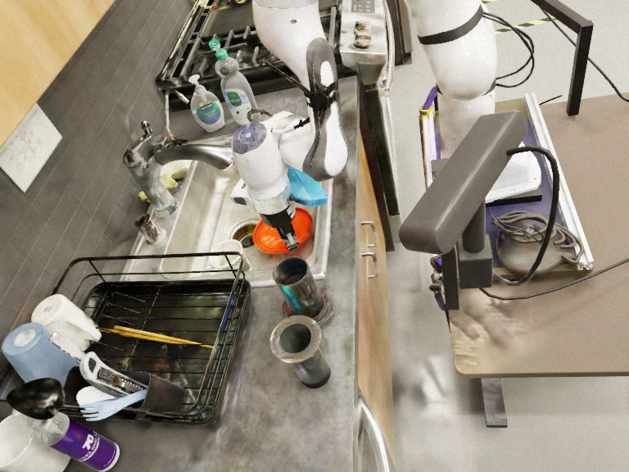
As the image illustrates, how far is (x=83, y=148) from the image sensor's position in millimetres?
1136

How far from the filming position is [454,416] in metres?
1.559

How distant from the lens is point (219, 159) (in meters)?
1.003

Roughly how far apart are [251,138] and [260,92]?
679mm

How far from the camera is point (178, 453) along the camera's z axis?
79.6 centimetres

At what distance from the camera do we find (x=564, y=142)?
120.1 centimetres

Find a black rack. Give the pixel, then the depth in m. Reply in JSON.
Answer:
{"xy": [219, 401], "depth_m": 0.784}

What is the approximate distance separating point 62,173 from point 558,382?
60.94 inches

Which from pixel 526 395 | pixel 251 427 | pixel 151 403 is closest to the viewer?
pixel 151 403

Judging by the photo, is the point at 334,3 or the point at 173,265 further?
the point at 334,3

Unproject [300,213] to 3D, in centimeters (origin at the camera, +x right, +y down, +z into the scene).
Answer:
(-3.5, -5.8, 123.4)

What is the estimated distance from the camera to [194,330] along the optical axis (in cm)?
93.6

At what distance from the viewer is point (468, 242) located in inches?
19.73

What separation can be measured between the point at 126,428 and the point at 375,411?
56.1 centimetres

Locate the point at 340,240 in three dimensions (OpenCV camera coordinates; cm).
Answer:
(5.4, 0.9, 101.5)

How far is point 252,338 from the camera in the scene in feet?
2.978

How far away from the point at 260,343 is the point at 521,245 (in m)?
0.547

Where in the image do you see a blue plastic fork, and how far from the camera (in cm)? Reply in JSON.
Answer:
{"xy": [105, 406], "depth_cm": 69.2}

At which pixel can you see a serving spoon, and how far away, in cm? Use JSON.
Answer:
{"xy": [40, 399], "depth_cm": 69.9}

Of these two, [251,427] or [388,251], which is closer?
[251,427]
